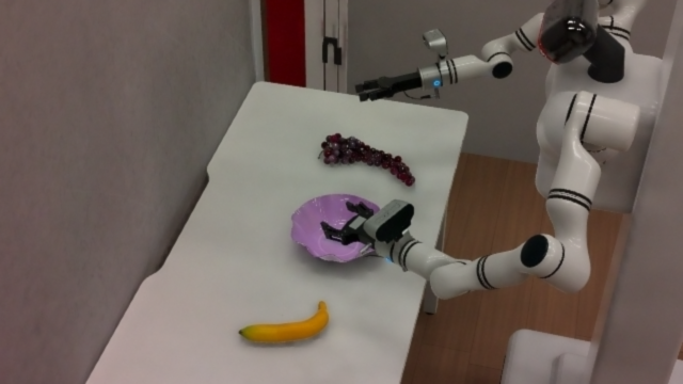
How much distance separates the camera from the yellow banana seen at (289, 335), in m?
2.04 m
What distance is there between the dark red grapes seen at (338, 150) and pixel (419, 254), in m?
0.75 m
Quick one: depth of pixel (610, 336), in m?
2.10 m
Identify whichever of pixel (361, 114) and pixel (171, 142) lies farther from the camera.
Pixel (361, 114)
Distance of pixel (490, 152) from the lens, in m?
3.71 m
Estimate the distance between the camera and the dark red grapes seen at (338, 150). (Unit: m)
2.51 m
